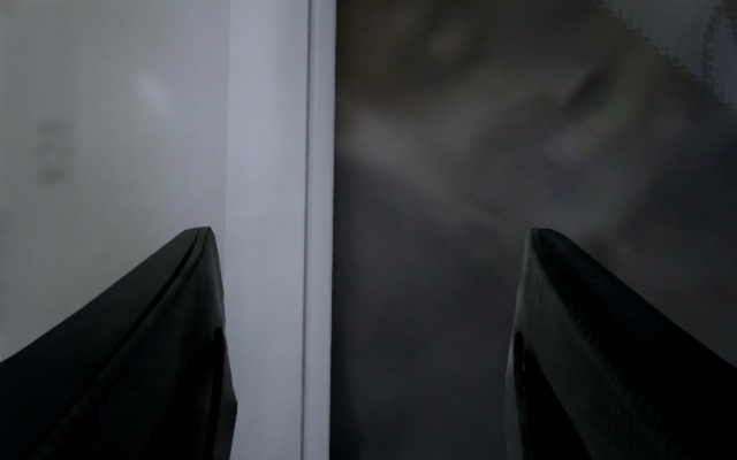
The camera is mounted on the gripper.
From where this photo was taken, how far away is the spot at (627, 58)? Measure in centimetres. Roughly is fine. Number only. Answer: 19
The spot at (348, 324) is how far from the camera? Measure in centimetres. Roughly is fine. Number only. Answer: 17
The spot at (400, 288) and the spot at (647, 77): distance? Measure in centimetres. Roughly is fine. Number only. Answer: 8
how far the spot at (402, 145) from the spot at (348, 324)
Measure in centimetres. Roughly is fine. Number only. Answer: 4
I need to know: is the spot at (647, 77) over 10 centimetres from the camera? True or false? Answer: true
Tell me the distance from the viewpoint to the spot at (400, 288). Measure in centimetres. Roughly is fine. Number only. Answer: 17
What is the direct line distance between the spot at (627, 58) and the spot at (380, 199)? Measure in centimetres. Roughly is fine. Number only. Answer: 7
From the viewpoint of this shot, is the spot at (402, 145) under 8 centimetres away? True or false? Answer: false
